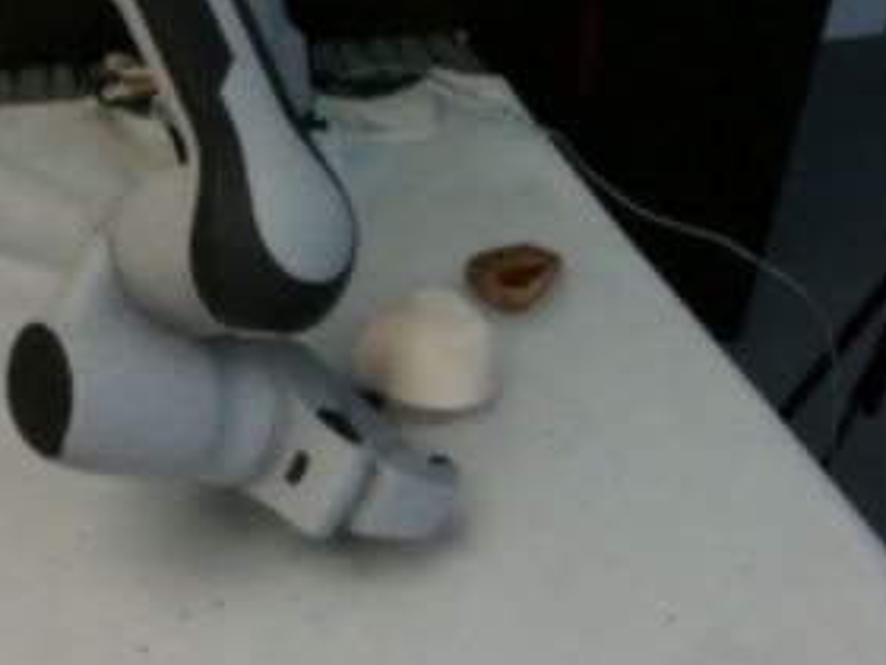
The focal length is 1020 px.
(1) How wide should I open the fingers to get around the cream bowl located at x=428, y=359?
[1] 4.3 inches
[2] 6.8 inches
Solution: 1
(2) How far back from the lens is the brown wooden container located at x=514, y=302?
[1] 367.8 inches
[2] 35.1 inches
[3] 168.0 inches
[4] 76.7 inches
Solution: 2
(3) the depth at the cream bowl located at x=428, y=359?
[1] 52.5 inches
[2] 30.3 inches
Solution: 2
